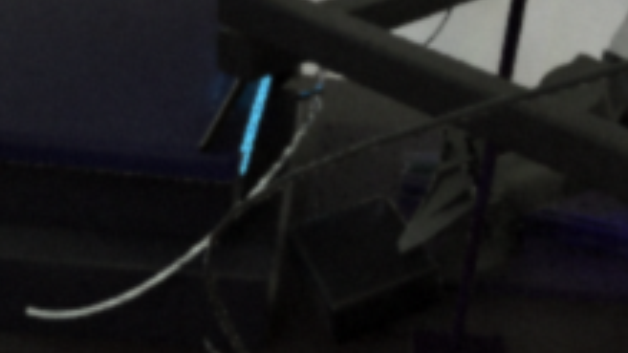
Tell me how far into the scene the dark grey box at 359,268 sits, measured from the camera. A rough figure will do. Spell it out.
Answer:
eighty-eight centimetres
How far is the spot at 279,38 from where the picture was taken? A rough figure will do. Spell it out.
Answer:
forty-eight centimetres
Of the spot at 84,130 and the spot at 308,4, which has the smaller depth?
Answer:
the spot at 308,4
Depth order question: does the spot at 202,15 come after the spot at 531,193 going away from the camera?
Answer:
yes
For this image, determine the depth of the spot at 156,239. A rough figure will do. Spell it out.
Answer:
eighty-seven centimetres
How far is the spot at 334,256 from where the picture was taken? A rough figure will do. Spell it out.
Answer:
eighty-nine centimetres
